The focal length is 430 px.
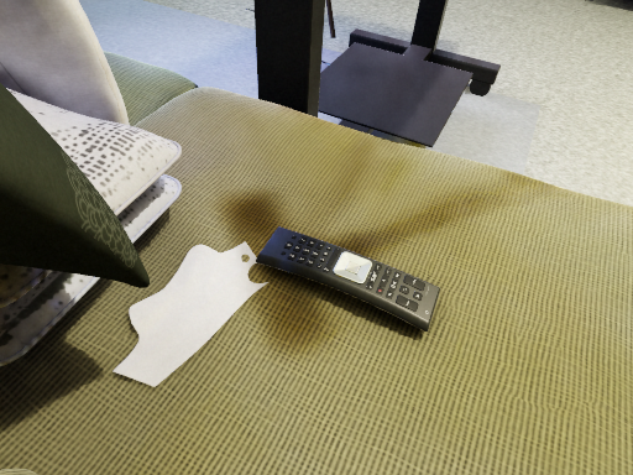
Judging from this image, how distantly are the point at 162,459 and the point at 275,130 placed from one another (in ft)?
1.473

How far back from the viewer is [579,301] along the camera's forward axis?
0.472 m

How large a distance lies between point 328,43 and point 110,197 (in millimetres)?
1734

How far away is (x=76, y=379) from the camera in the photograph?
1.299ft

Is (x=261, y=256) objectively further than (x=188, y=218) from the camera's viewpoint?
No

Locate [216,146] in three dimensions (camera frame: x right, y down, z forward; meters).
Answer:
(-0.142, -0.129, 0.613)

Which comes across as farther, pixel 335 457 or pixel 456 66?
pixel 456 66

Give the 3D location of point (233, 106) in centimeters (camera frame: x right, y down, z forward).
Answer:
(-13.0, -20.4, 67.4)

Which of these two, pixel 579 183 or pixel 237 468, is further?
pixel 579 183

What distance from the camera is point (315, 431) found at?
372mm

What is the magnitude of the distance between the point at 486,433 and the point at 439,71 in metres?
1.328

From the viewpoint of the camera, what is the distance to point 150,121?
643 millimetres

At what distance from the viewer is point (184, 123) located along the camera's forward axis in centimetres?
63.9

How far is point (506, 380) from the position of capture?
40.8 cm

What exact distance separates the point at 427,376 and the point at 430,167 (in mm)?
309

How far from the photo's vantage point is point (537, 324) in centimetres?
45.0

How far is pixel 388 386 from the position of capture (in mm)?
404
